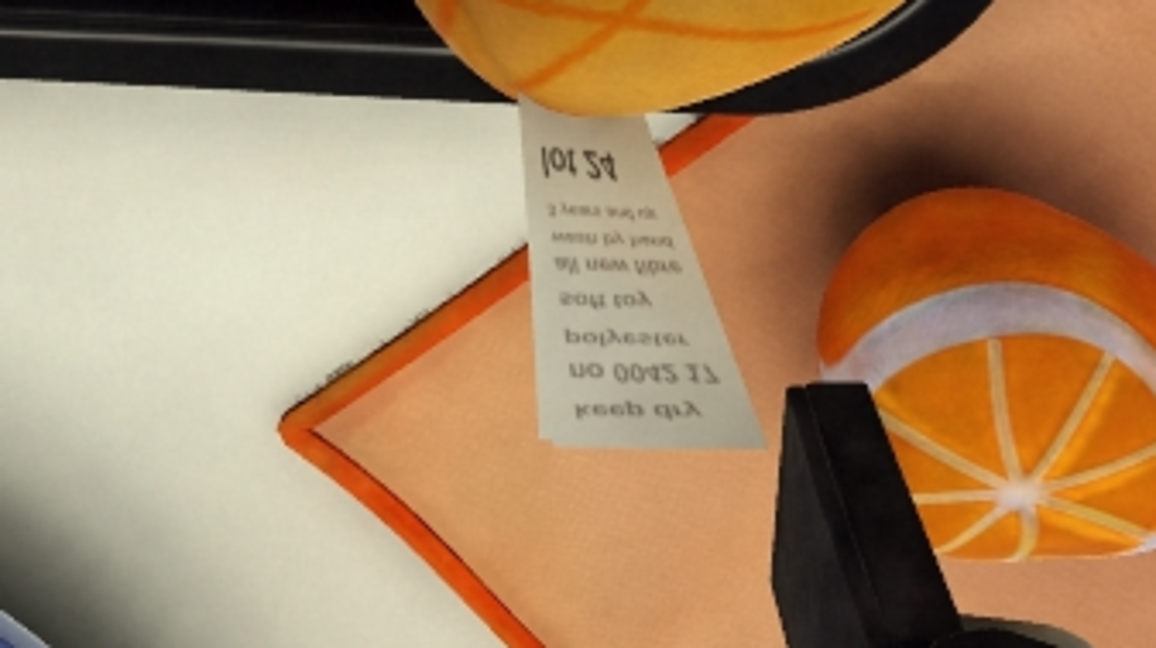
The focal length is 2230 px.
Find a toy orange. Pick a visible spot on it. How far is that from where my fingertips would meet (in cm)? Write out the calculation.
Where the fingertips would meet: at (367, 412), depth ≈ 20.3 cm
Toy orange: at (1030, 413), depth ≈ 28.6 cm
Forward = object depth - fingertip depth = 28.6 - 20.3 = 8.3 cm
Right of the fingertips ≈ 8.4 cm
Down from the fingertips ≈ 0.9 cm
Total distance = √(forward² + right² + down²) = √(8.3² + 8.4² + 0.9²) = 11.8 cm
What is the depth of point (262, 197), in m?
0.330
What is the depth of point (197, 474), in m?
0.354
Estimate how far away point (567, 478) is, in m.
0.350
